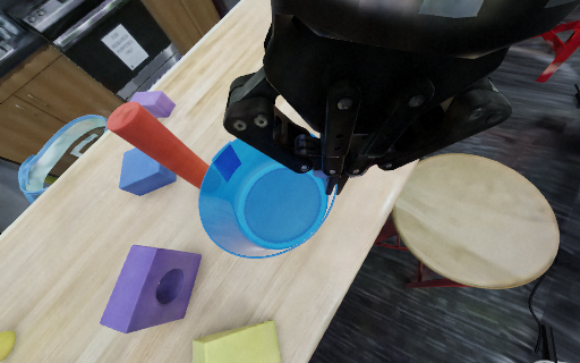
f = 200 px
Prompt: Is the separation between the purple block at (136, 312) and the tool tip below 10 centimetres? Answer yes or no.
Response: No.

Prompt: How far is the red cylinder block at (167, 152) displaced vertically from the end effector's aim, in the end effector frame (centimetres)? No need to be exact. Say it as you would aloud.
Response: Six centimetres up.

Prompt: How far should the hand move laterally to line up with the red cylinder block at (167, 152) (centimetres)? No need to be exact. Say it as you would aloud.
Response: Seventeen centimetres left.

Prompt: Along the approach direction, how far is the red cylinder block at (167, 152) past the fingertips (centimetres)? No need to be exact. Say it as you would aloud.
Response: Three centimetres.

